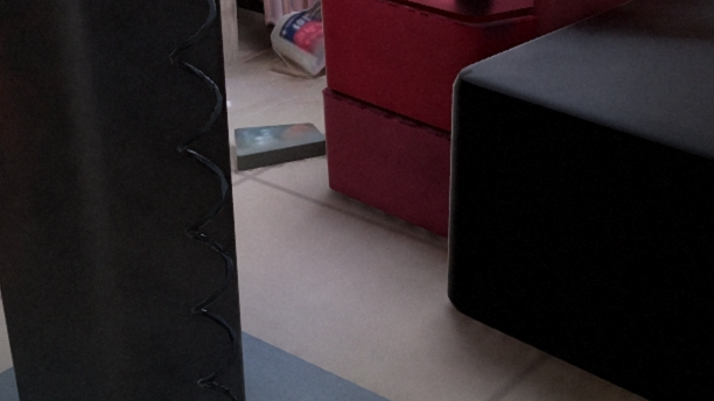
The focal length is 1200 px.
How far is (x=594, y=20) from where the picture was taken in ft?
4.870

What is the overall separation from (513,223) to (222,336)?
1.256ft

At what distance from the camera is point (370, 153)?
1656 mm

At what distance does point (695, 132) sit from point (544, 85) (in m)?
0.184

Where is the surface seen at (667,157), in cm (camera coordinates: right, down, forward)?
(30.2, -4.1, 115.6)

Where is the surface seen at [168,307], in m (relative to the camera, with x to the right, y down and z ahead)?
(-0.162, 0.092, 1.038)

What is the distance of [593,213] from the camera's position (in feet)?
4.073

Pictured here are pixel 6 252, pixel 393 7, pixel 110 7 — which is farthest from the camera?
pixel 393 7

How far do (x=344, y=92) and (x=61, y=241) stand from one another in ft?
2.401

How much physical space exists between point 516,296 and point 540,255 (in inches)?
2.79

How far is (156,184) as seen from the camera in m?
0.986

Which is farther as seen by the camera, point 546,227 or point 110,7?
point 546,227

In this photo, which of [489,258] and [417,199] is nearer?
[489,258]

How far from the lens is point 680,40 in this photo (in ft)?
4.646

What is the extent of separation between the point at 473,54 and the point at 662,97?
0.951ft

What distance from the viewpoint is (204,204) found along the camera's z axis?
103.7 cm

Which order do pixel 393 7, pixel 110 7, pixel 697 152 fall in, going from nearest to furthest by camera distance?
1. pixel 110 7
2. pixel 697 152
3. pixel 393 7

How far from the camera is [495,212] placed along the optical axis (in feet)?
4.394

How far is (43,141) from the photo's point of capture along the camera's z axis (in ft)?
3.111

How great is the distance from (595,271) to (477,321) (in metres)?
0.207

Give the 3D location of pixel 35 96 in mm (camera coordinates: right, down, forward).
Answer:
(-246, -80, 933)

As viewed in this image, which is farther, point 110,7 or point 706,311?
point 706,311

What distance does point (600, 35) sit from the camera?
1.433m
